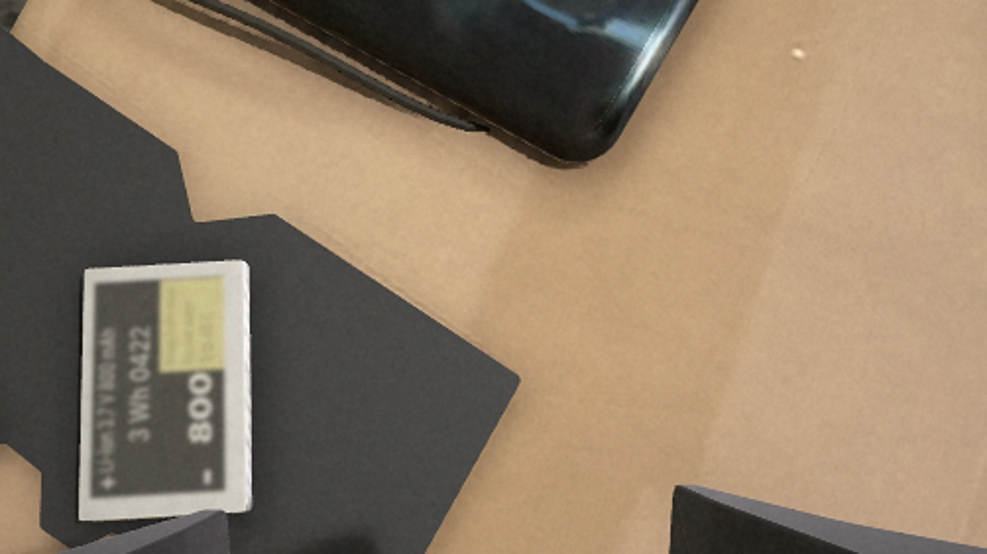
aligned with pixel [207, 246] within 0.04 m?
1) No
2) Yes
1)
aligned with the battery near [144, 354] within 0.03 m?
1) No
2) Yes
1)
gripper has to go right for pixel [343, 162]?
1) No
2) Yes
1)
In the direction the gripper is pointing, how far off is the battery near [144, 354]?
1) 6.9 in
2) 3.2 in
2)
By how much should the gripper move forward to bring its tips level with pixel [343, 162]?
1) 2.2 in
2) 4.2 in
2)
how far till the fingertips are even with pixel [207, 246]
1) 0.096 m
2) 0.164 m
1)
